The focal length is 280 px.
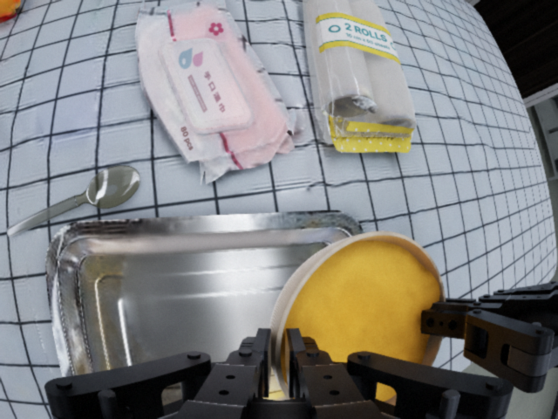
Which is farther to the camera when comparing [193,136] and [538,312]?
[193,136]

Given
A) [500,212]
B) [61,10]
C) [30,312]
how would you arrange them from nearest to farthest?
[30,312]
[61,10]
[500,212]

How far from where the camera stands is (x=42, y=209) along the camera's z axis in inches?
6.75

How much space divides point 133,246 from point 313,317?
0.135 m

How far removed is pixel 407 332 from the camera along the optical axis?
15.4 centimetres

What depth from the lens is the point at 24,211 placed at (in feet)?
0.543

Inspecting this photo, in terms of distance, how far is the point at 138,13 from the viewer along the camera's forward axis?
21.0 cm

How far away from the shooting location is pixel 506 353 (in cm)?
8.2

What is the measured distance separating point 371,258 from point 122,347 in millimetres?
194

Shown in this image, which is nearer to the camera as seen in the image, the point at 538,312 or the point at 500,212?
the point at 538,312

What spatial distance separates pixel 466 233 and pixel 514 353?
0.271 m

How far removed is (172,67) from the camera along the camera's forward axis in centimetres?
19.2

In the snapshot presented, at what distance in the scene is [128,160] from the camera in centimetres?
19.9

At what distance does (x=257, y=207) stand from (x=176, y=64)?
136 mm

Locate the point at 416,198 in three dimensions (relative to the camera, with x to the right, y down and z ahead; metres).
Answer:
(0.149, -0.012, 0.279)

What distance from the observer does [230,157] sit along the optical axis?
21.6 cm

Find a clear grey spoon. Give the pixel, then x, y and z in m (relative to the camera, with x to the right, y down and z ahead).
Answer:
(121, 182), at (-0.123, -0.021, 0.193)

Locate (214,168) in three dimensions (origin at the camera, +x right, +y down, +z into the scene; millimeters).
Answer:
(-50, -32, 212)
